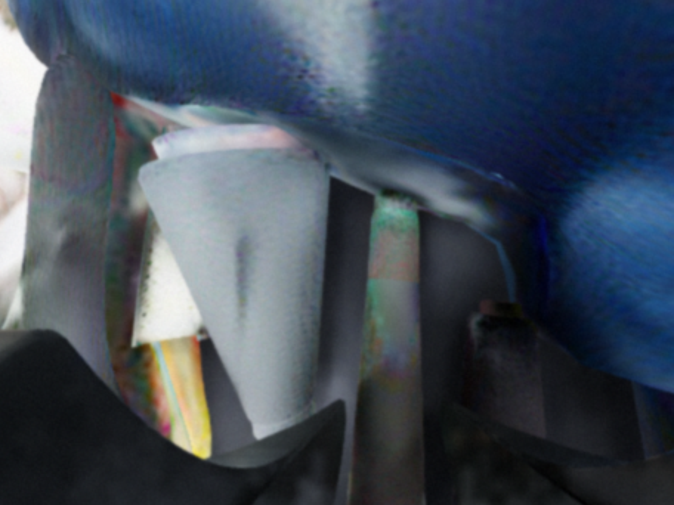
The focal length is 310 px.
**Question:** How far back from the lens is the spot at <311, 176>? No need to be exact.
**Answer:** 0.11 metres

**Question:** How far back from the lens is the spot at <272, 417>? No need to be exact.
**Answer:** 0.12 metres

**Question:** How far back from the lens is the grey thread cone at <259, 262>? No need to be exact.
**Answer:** 0.10 metres

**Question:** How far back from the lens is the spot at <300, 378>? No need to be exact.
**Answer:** 0.12 metres

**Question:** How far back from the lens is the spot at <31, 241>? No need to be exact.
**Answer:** 0.16 metres

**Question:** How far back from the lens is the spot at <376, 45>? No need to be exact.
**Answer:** 0.06 metres

